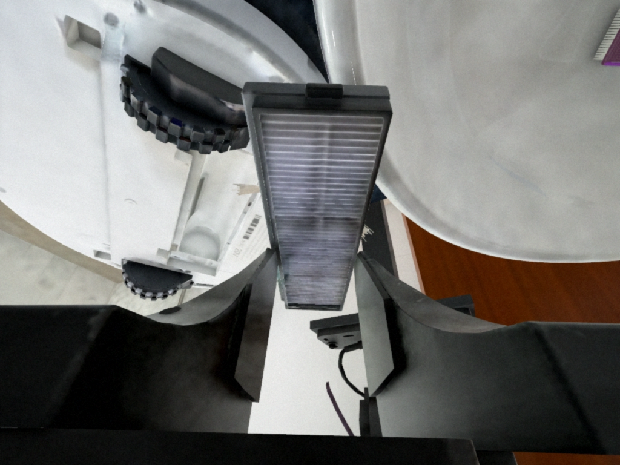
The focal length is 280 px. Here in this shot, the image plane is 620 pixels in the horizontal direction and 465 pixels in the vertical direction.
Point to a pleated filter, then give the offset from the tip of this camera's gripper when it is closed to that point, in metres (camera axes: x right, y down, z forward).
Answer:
(332, 187), offset (0.006, -0.025, -0.037)

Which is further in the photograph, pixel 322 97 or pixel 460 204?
pixel 460 204

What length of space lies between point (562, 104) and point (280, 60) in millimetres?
225

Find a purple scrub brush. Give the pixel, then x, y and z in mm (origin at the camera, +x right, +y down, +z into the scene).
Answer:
(606, 57), at (206, -122, 194)

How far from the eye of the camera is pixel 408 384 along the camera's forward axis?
74mm

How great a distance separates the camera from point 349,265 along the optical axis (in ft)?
0.488

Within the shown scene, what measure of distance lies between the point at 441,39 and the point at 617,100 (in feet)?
0.543

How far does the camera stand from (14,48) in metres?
0.172

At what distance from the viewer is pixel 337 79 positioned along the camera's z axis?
0.117 m

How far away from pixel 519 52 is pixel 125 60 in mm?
263

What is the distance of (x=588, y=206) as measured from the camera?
23.5 centimetres

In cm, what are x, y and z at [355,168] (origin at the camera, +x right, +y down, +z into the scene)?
(1.6, -2.2, 9.8)

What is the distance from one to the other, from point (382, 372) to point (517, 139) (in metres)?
0.237

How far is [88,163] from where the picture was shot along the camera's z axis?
0.791 ft

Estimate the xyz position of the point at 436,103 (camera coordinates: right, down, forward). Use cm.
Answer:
(8.9, -9.0, 19.7)

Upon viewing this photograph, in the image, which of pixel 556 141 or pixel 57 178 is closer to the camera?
pixel 556 141

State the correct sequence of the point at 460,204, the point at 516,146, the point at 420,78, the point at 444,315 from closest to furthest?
the point at 444,315
the point at 420,78
the point at 460,204
the point at 516,146

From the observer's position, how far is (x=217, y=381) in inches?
2.77

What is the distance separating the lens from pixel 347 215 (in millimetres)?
117
